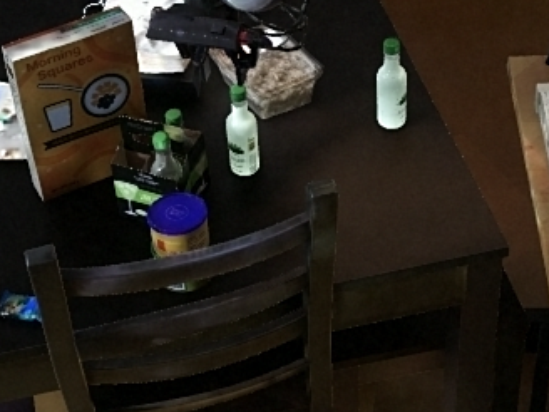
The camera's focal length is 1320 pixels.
[request] i need the depth for the black chair seen at column 184, row 406
(in feet) Roughly is fine.
[reply] 7 ft
[request] 5 ft — is the spot at pixel column 354, row 159 closer than that to the camera? True or false?
[reply] False
[request] Less than 3 ft from the camera: is that where the white bottle seen at column 389, row 106 is? True or false?
[reply] False
[request] I'd like the distance from the camera to the orange box seen at column 77, row 113. (in feet) Roughly is fine.
[reply] 7 ft
